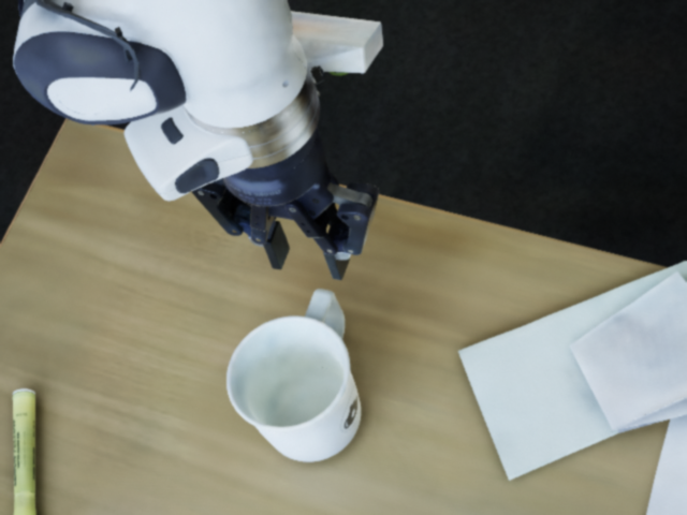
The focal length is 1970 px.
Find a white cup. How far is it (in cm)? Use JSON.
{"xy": [284, 358], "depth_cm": 153.5}
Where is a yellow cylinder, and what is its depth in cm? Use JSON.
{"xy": [22, 481], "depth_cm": 156.4}
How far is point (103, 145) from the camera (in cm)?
172.4
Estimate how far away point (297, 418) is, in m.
1.55
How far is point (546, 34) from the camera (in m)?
2.57
